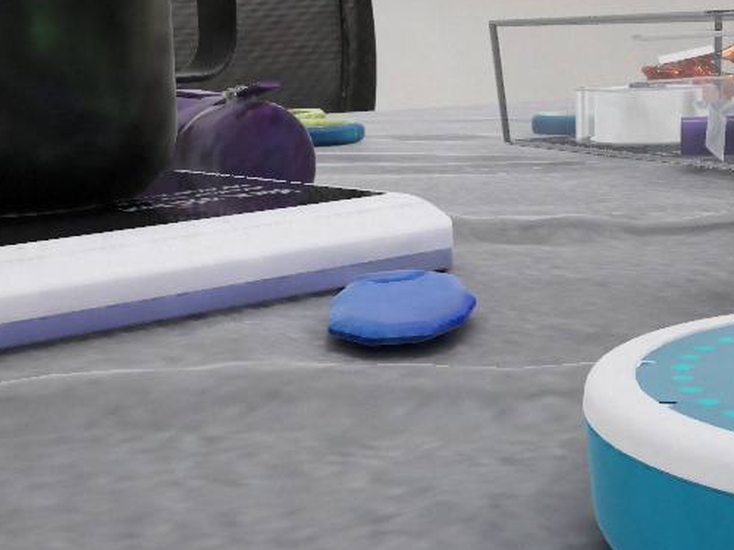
Estimate how far from the lens the spot at (0, 203) is. Answer in metres. Roughly is fine. Leave out the unit.
=> 0.33
Give me the range from the camera to the spot at (520, 288). Answer in metres. Roughly is fine. Leave out the unit.
=> 0.32
Checking: how far is the spot at (44, 492) from my camera right now, in metres? Roughly is fine. Leave out the unit.
=> 0.19
Compute the depth of the spot at (187, 72) in camera coordinates. Answer in metres. Roughly is fine. Leave out the unit.
=> 0.39
